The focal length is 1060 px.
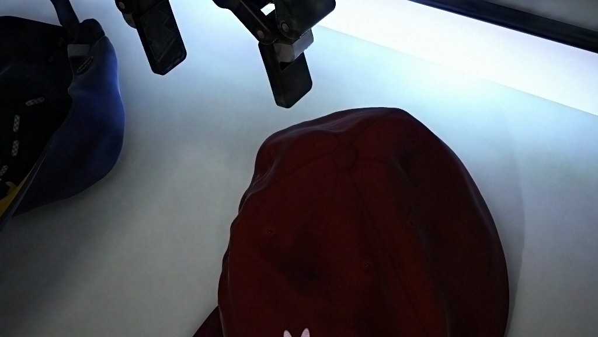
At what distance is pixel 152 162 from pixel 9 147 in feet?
0.344

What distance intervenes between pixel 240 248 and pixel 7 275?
0.206 metres

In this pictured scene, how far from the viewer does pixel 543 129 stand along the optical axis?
745mm

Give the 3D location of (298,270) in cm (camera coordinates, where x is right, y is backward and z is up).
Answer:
(0.0, -60.4, -5.8)

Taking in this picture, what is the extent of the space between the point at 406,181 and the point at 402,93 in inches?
7.59

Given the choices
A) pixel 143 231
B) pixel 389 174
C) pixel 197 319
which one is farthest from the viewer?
pixel 143 231

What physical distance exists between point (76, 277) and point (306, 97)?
21.5 centimetres

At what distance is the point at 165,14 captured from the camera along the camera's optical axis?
0.565 m

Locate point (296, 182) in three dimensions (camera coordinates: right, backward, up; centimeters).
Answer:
(-0.1, -59.9, -0.8)

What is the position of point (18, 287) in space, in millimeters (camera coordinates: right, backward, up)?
(-190, -717, -81)

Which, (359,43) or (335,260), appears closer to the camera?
(335,260)

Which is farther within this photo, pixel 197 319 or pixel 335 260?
pixel 197 319

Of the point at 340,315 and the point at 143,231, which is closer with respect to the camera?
the point at 340,315

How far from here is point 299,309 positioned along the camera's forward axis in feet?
1.938

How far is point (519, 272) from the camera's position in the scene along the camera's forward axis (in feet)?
2.220

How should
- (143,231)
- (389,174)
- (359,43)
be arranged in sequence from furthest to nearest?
(359,43)
(143,231)
(389,174)

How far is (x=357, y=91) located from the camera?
0.788m

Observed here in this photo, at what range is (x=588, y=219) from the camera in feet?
2.280

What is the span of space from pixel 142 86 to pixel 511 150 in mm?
286

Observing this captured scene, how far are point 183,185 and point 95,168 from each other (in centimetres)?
6.3

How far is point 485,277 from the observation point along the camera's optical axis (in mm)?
630

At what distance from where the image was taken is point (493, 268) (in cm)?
64.0

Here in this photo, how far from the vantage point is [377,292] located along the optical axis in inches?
23.67
